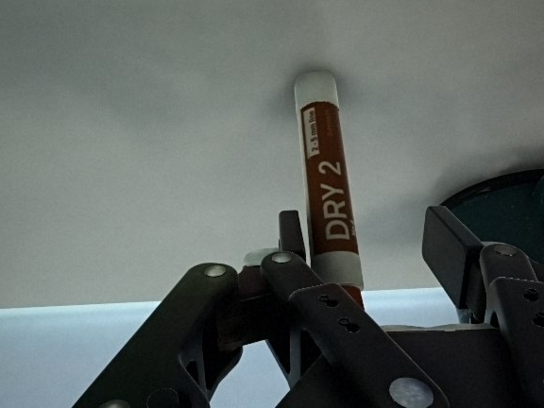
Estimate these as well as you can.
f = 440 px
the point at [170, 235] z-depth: 32.4 cm.
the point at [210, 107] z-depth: 20.1 cm.
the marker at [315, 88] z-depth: 17.7 cm.
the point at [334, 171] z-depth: 16.0 cm.
